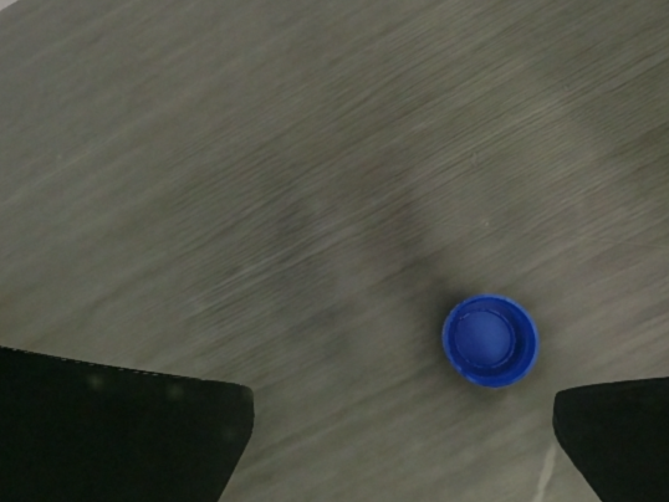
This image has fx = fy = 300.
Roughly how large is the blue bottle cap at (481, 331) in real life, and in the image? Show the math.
Physical size ≈ 3.1 cm
Opposite edges: (456, 305), (525, 375)
Apparent size = √((525 - 456)² + (375 - 305)²) = 98 px
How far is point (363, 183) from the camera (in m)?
0.13
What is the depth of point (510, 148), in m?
0.12
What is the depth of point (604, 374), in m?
0.11
